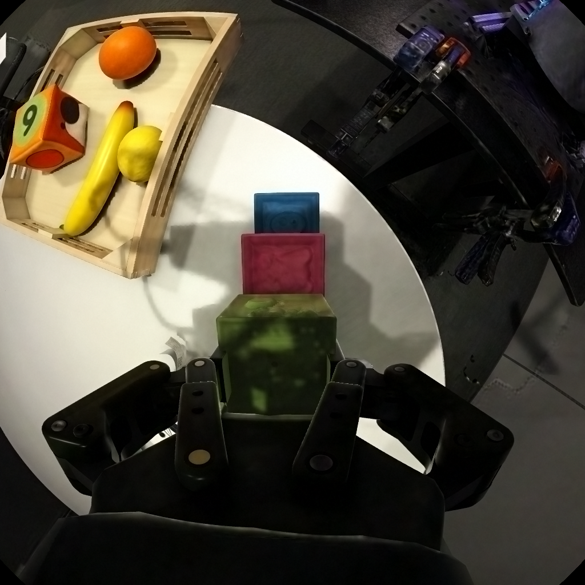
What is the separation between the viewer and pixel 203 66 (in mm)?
188

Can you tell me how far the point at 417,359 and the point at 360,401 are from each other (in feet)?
0.890

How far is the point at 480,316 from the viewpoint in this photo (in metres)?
1.066

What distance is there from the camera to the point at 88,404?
65mm

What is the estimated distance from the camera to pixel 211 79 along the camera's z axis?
210 mm

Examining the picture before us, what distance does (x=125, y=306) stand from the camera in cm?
28.8

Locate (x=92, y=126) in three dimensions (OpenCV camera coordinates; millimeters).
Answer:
(-255, -212, 237)

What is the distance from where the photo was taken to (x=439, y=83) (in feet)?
0.512

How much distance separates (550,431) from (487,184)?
3.516ft

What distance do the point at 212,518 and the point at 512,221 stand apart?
0.398 metres

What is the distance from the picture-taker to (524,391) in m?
0.863

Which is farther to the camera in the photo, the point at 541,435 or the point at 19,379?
the point at 541,435

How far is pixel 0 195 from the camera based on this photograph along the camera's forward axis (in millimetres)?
202

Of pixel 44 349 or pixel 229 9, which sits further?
pixel 229 9

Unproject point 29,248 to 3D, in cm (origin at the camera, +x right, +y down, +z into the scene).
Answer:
(-39.3, -6.6, 27.0)

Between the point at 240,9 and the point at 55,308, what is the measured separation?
1449mm

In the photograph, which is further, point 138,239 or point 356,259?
point 356,259
